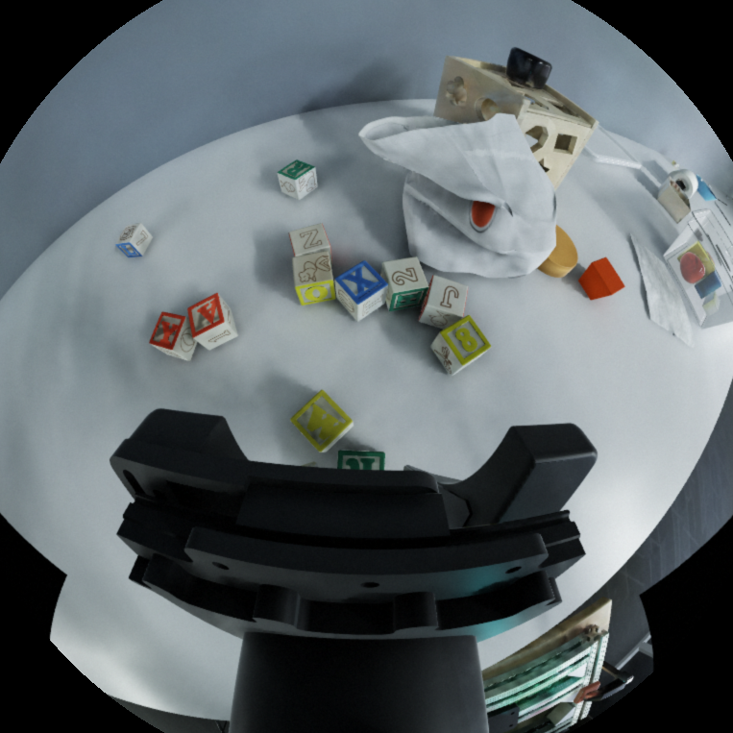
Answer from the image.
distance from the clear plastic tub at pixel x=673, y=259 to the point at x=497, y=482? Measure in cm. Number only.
59.5
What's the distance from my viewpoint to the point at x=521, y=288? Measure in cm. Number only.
25.1
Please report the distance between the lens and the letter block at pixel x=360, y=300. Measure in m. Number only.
0.206
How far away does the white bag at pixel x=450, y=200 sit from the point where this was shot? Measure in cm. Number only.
21.4
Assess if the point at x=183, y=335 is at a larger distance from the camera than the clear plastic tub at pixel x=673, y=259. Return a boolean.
false
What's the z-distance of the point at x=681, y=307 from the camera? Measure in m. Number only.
0.266
